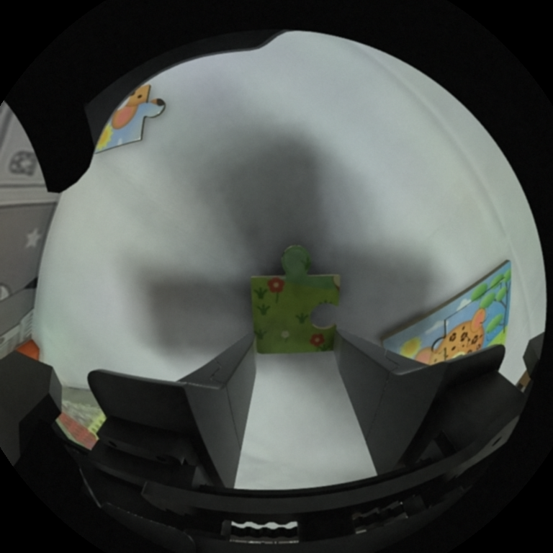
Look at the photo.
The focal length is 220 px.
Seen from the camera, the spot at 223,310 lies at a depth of 12.4 centimeters.
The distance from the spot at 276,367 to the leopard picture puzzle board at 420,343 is 10.1 centimeters.
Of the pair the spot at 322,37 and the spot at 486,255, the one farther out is the spot at 486,255.
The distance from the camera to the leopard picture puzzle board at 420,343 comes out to 13.0 centimeters.
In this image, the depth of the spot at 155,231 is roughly 11.2 centimeters.
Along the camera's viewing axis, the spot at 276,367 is 13.4 centimeters out.
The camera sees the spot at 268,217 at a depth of 11.2 centimeters.
